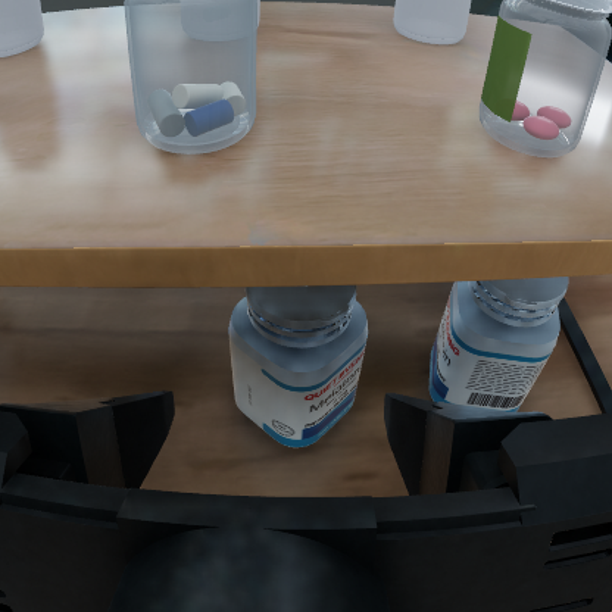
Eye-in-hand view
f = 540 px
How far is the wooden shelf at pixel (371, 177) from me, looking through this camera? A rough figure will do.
about 5 inches

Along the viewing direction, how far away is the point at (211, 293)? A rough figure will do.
about 12 inches

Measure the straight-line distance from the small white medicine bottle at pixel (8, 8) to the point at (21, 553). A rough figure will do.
about 8 inches

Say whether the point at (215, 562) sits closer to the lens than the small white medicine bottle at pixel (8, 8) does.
yes

